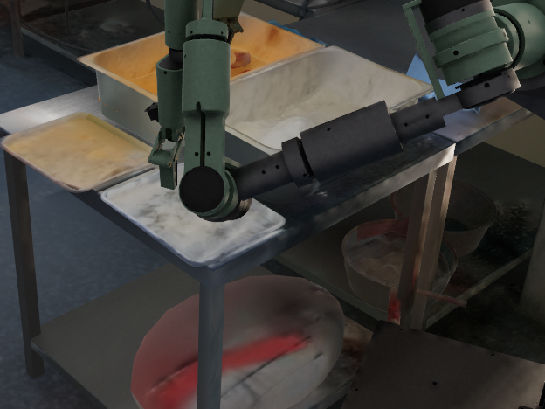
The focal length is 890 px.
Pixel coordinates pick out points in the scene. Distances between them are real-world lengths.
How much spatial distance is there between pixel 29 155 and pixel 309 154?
39.80 inches

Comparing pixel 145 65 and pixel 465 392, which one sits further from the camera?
pixel 145 65

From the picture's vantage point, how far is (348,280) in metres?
2.643

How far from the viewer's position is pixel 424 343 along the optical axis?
2.200 m

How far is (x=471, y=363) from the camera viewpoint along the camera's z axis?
2147 mm

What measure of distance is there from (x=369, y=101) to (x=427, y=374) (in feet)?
2.218

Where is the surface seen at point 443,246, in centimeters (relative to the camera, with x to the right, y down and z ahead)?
(51.5, 12.8, 269.7)

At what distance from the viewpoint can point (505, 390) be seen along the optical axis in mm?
2074

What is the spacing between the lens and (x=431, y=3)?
1.114 meters

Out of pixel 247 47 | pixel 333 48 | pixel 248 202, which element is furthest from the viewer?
pixel 247 47

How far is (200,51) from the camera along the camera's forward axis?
114.7 centimetres

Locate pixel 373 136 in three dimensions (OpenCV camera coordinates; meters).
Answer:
(0.129, -0.087, 1.140)

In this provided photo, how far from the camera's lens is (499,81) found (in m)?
1.105

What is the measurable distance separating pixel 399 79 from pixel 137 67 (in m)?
0.652

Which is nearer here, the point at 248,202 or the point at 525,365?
the point at 248,202

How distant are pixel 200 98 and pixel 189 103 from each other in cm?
1.8

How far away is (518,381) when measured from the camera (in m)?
2.102
